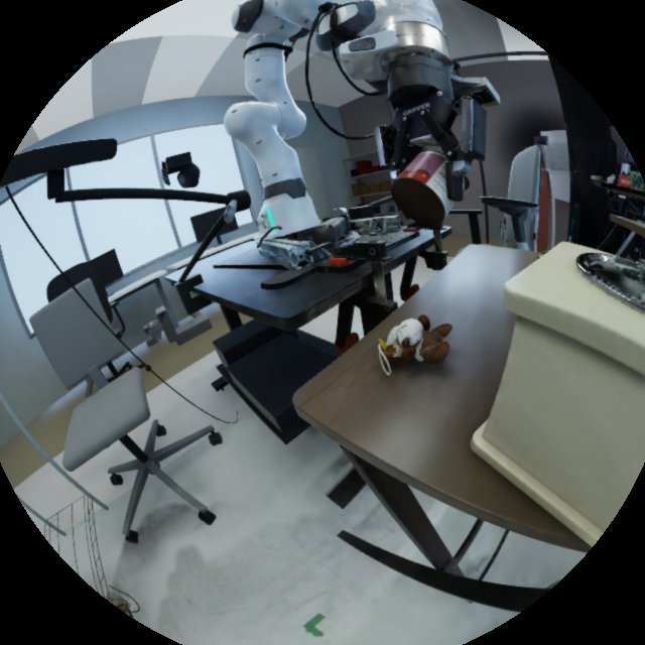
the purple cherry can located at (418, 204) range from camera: 21.1cm
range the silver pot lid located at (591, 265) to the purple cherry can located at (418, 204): 17.2cm
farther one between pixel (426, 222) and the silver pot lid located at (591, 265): Pixel (426, 222)
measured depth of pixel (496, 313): 24.9cm
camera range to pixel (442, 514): 53.5cm
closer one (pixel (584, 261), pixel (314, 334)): Pixel (584, 261)
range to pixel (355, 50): 13.9cm
